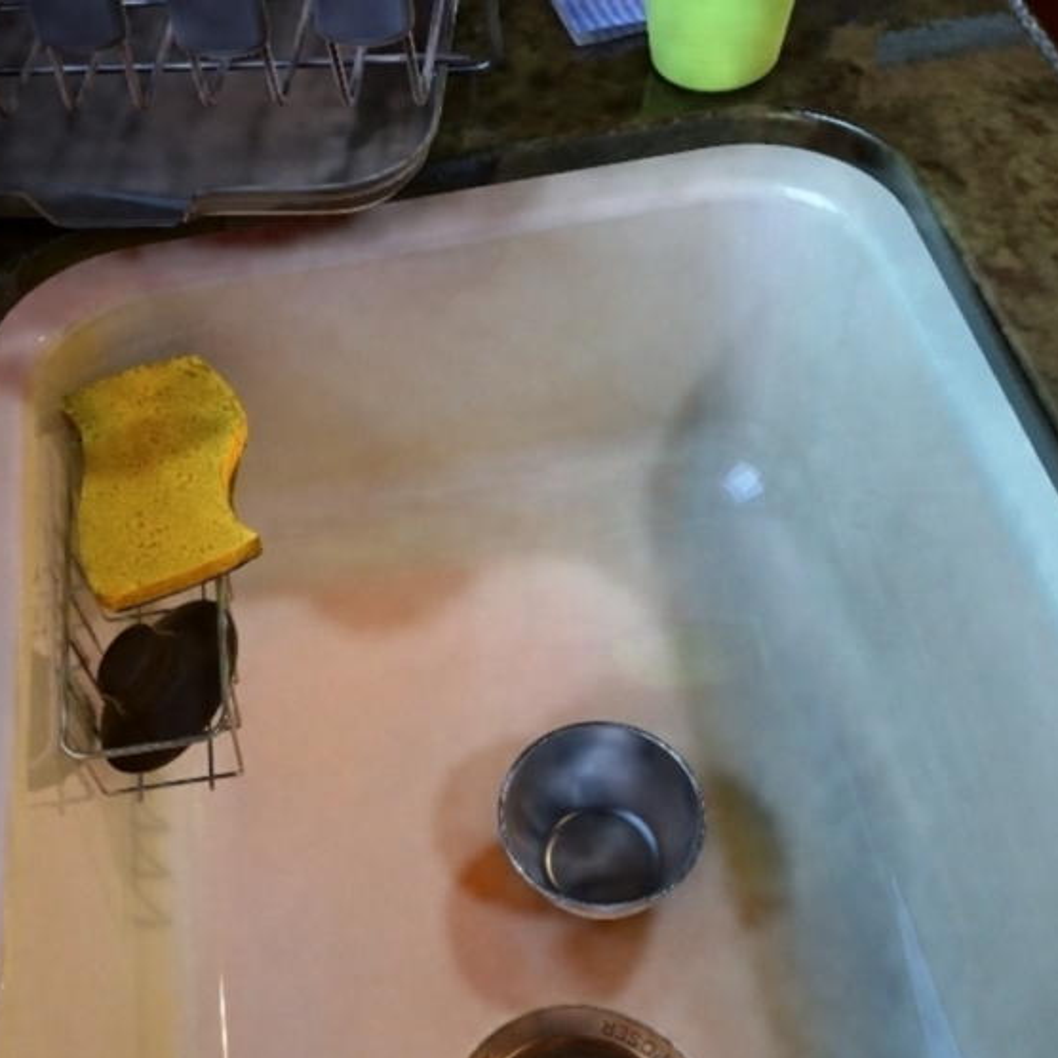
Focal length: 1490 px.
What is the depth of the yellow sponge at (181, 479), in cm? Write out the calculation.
True span ≈ 6.9 cm
Opposite edges: (82, 494), (237, 472)
Span in pixels = √((237 - 82)² + (494 - 472)²) = 157 px
Distance = focal length × true span / span in pixels = 1490 × 6.9 / 157 = 65.5 cm
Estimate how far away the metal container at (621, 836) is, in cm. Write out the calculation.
True span ≈ 9.0 cm
Opposite edges: (530, 745), (673, 888)
Span in pixels = √((673 - 530)² + (888 - 745)²) = 202 px
Distance = focal length × true span / span in pixels = 1490 × 9.0 / 202 = 66.4 cm
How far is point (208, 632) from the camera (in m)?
0.637
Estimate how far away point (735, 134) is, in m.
0.676
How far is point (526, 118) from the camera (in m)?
0.680
